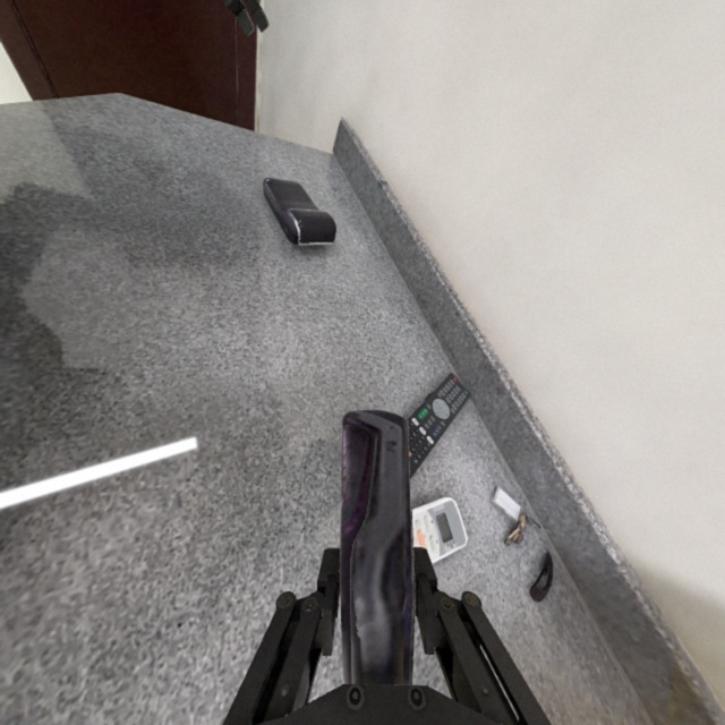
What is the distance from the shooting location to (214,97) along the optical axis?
1038mm

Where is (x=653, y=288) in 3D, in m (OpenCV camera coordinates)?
(0.294, -0.075, 0.237)

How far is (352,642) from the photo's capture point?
7.7 centimetres

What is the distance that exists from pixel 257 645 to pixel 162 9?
1.698 meters

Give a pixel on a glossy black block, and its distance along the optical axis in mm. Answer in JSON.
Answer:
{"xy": [377, 568], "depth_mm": 84}

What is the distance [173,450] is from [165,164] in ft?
1.516

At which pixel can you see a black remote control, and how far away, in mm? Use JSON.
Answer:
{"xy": [441, 400], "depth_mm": 359}

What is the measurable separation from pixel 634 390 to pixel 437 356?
24.1 centimetres

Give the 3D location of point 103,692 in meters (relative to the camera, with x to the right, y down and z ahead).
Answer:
(-0.172, 0.220, 0.156)

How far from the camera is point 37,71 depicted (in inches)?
32.43

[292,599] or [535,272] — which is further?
[535,272]

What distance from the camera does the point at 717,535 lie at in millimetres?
231

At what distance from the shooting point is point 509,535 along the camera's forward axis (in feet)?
1.038

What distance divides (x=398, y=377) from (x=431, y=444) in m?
0.110

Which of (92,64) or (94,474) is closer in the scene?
(94,474)

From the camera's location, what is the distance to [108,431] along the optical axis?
21.5 centimetres

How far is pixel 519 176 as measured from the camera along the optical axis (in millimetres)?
314

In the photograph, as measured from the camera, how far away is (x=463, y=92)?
35.3cm

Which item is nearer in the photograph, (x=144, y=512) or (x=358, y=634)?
(x=358, y=634)
